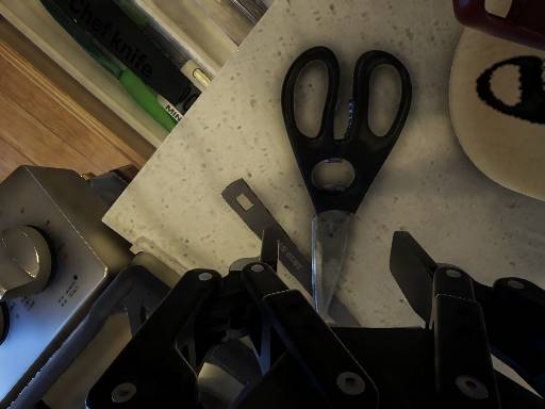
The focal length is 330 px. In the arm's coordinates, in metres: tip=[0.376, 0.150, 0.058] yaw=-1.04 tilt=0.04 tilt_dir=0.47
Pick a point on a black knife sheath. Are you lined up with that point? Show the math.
Black knife sheath: at (143, 51)
Spot straight below the gripper: (316, 208)
Gap right in the picture ≈ -0.174 m
Gap up in the picture ≈ 0.124 m
Picture right, in the arm's axes = (cos(yaw), sin(yaw)) = (cos(-1.04), sin(-1.04)) = (0.506, -0.862)
Picture up, in the arm's axes = (-sin(yaw), cos(yaw)) = (0.862, 0.506)
Move = gap right × picture right + gap up × picture up = -0.174 × (0.506, -0.862) + 0.124 × (0.862, 0.506) = (0.019, 0.213) m
Target = tip + move = (0.376, 0.150) + (0.019, 0.213) = (0.395, 0.363) m
Distance to move = √(0.019² + 0.213²) = 0.214 m
Lined up (within 0.02 m)? 0.214 ≥ 0.02, so no
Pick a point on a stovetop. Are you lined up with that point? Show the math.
Stovetop: at (144, 284)
Spot straight below the gripper: (316, 208)
Gap right in the picture ≈ -0.118 m
Gap up in the picture ≈ -0.048 m
Picture right, in the arm's axes = (cos(yaw), sin(yaw)) = (cos(-1.04), sin(-1.04)) = (0.506, -0.862)
Picture up, in the arm's axes = (-sin(yaw), cos(yaw)) = (0.862, 0.506)
Move = gap right × picture right + gap up × picture up = -0.118 × (0.506, -0.862) + (-0.048) × (0.862, 0.506) = (-0.101, 0.077) m
Target = tip + move = (0.376, 0.150) + (-0.101, 0.077) = (0.275, 0.227) m
Distance to move = √((-0.101)² + 0.077²) = 0.127 m
Lined up (within 0.02 m)? 0.127 ≥ 0.02, so no
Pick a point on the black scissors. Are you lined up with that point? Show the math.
Black scissors: at (335, 233)
Spot straight below the gripper: (316, 208)
Gap right in the picture ≈ 0.014 m
Gap up in the picture ≈ -0.020 m
Picture right, in the arm's axes = (cos(yaw), sin(yaw)) = (cos(-1.04), sin(-1.04)) = (0.506, -0.862)
Picture up, in the arm's axes = (-sin(yaw), cos(yaw)) = (0.862, 0.506)
Move = gap right × picture right + gap up × picture up = 0.014 × (0.506, -0.862) + (-0.020) × (0.862, 0.506) = (-0.010, -0.022) m
Target = tip + move = (0.376, 0.150) + (-0.010, -0.022) = (0.366, 0.128) m
Distance to move = √((-0.010)² + (-0.022)²) = 0.024 m
Lined up (within 0.02 m)? 0.024 ≥ 0.02, so no
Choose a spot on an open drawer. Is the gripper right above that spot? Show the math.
Open drawer: at (135, 152)
Spot straight below the gripper: (316, 208)
Gap right in the picture ≈ -0.163 m
Gap up in the picture ≈ 0.027 m
Picture right, in the arm's axes = (cos(yaw), sin(yaw)) = (cos(-1.04), sin(-1.04)) = (0.506, -0.862)
Picture up, in the arm's axes = (-sin(yaw), cos(yaw)) = (0.862, 0.506)
Move = gap right × picture right + gap up × picture up = -0.163 × (0.506, -0.862) + 0.027 × (0.862, 0.506) = (-0.059, 0.154) m
Target = tip + move = (0.376, 0.150) + (-0.059, 0.154) = (0.317, 0.304) m
Distance to move = √((-0.059)² + 0.154²) = 0.165 m
Lined up (within 0.02 m)? 0.165 ≥ 0.02, so no
